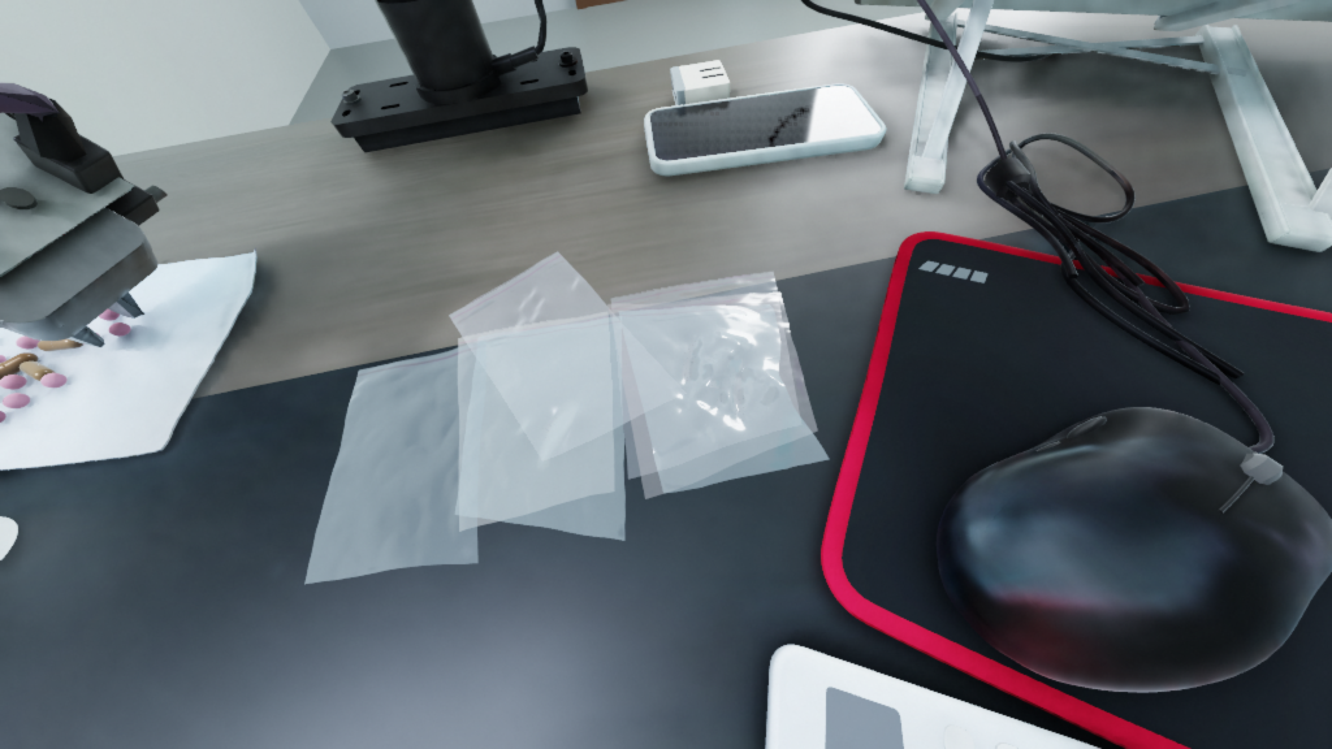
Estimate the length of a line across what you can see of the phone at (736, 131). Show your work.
Real span ≈ 16.3 cm
Edges: (646, 144), (876, 113)
Apparent span = √((876 - 646)² + (144 - 113)²) = 232 px
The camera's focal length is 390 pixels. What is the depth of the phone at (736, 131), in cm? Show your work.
Distance from the camera = focal length × real span / apparent span = 390 × 16.3 / 232 = 27.4 cm
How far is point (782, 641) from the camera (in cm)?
13.0
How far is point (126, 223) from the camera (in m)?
0.128
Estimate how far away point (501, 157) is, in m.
0.302
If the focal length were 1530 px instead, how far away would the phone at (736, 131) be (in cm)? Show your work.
Distance from the camera = focal length × real span / apparent span = 1530 × 16.3 / 232 = 107.5 cm
